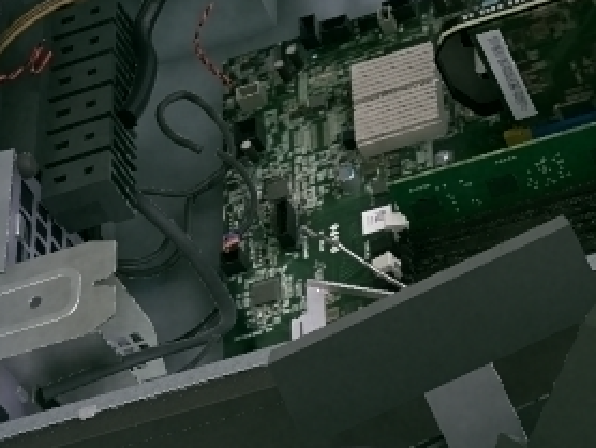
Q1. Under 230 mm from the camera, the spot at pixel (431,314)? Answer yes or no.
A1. no

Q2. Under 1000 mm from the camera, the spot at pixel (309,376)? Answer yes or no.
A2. yes

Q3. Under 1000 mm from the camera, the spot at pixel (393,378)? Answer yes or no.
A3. yes

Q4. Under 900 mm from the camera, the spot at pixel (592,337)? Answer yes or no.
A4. yes

